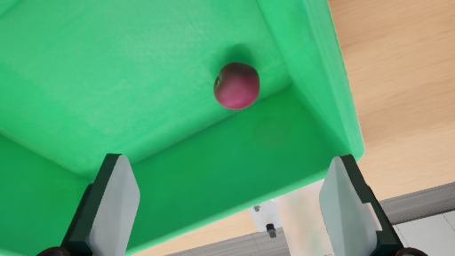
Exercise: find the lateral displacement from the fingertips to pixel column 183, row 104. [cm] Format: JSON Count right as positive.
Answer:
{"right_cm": -5.9}
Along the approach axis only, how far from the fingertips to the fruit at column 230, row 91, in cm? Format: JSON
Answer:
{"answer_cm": 14.8}
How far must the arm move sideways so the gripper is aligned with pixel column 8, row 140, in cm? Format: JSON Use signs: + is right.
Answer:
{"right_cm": -28.4}
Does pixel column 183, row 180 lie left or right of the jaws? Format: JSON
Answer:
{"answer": "left"}
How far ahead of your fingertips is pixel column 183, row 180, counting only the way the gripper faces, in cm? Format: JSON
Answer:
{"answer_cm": 13.1}
